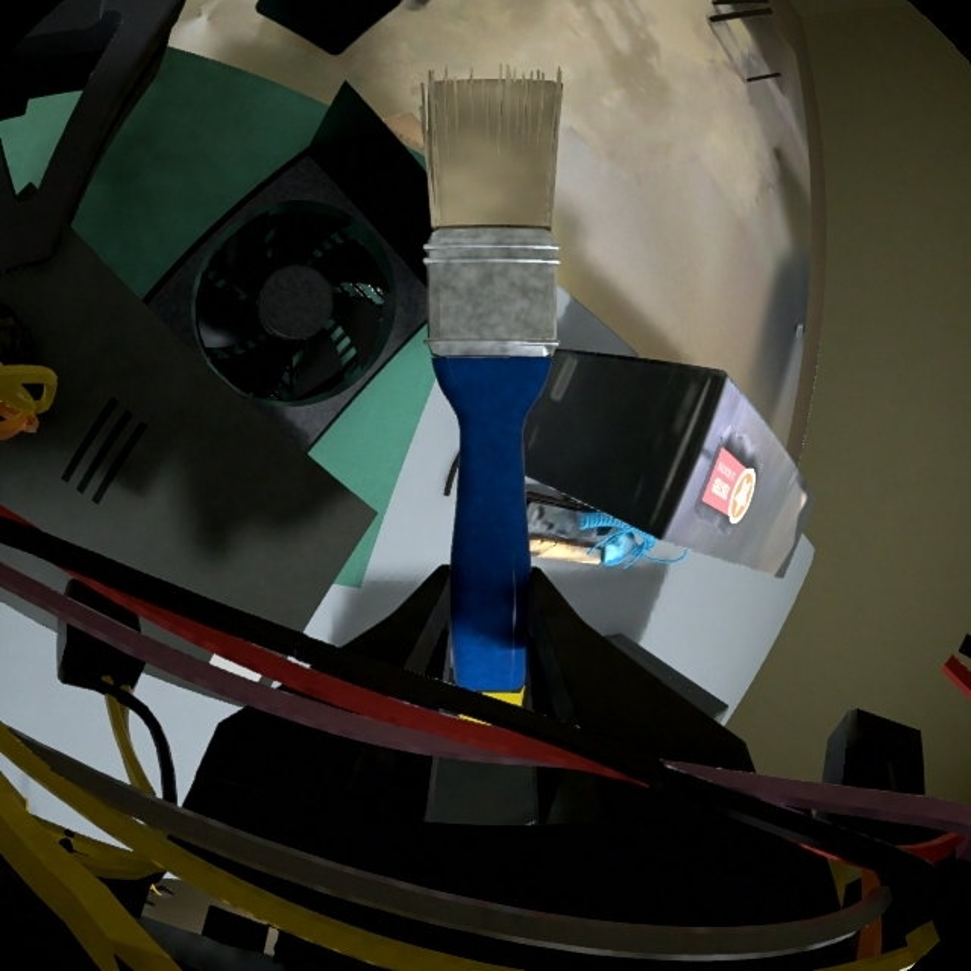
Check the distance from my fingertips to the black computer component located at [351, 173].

23.2 cm

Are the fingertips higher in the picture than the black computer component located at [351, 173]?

no

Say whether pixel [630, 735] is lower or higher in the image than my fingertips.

lower

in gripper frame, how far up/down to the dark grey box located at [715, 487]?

3.7 cm down

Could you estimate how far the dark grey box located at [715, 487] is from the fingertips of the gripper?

18.2 cm

